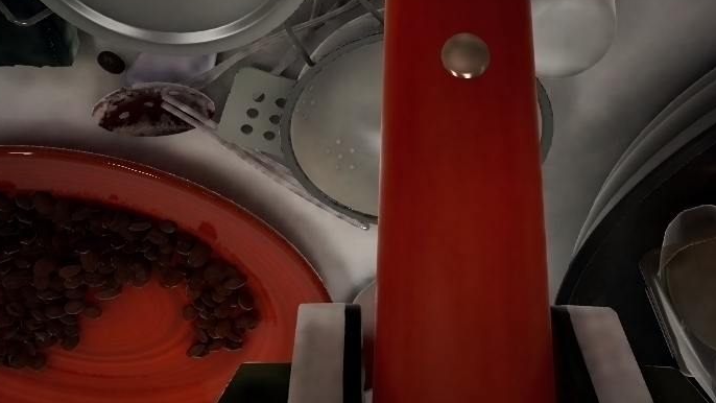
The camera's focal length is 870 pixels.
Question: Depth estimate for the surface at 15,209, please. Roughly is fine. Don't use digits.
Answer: thirty-eight centimetres

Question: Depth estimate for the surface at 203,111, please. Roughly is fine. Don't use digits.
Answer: thirty-five centimetres

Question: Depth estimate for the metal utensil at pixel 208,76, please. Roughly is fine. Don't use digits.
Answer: thirty-three centimetres

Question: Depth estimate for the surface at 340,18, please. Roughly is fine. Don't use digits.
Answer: thirty-two centimetres

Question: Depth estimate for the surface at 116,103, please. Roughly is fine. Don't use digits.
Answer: thirty-three centimetres

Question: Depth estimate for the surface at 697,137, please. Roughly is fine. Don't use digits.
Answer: twenty-nine centimetres

